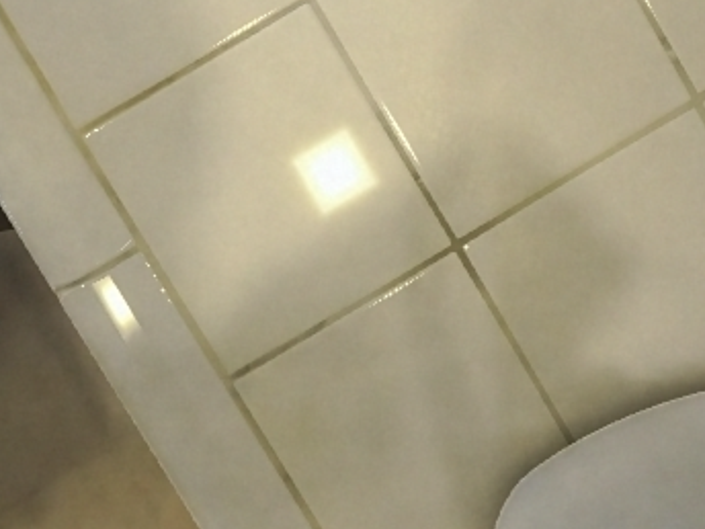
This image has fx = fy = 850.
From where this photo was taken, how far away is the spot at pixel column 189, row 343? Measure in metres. about 0.338 m
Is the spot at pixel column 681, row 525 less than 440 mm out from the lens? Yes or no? yes
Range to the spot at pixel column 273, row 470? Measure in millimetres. about 344 mm
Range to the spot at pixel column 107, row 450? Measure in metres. about 1.283 m
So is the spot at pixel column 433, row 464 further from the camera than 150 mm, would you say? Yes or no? yes
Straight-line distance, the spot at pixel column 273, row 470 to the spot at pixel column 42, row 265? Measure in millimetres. about 120 mm
